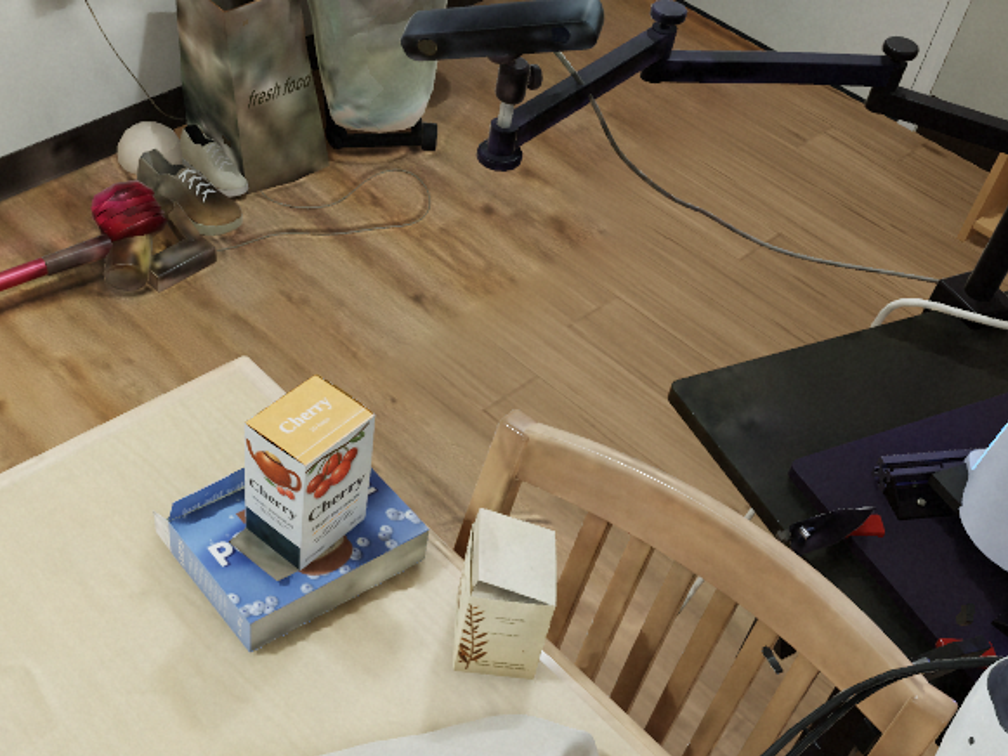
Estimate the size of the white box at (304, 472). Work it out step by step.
True size ≈ 17.5 cm
Edges: (291, 573), (317, 374)
Apparent size = sqrt((317 - 291)^2 + (573 - 374)^2) = 201 px
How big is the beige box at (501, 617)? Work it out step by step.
True size ≈ 13.9 cm
Edges: (489, 674), (523, 522)
Apparent size = sqrt((523 - 489)^2 + (674 - 522)^2) = 156 px
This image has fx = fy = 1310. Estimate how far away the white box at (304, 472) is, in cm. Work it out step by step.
Depth = focal length * true size / apparent size = 1310 * 17.5 / 201 = 114.1 cm
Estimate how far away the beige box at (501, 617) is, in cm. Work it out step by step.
Depth = focal length * true size / apparent size = 1310 * 13.9 / 156 = 116.7 cm
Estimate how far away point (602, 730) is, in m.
1.118
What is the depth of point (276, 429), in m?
1.073
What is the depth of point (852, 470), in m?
1.265
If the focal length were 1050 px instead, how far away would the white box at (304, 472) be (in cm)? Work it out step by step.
Depth = focal length * true size / apparent size = 1050 * 17.5 / 201 = 91.4 cm
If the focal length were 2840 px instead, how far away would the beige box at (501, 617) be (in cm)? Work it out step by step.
Depth = focal length * true size / apparent size = 2840 * 13.9 / 156 = 253.1 cm
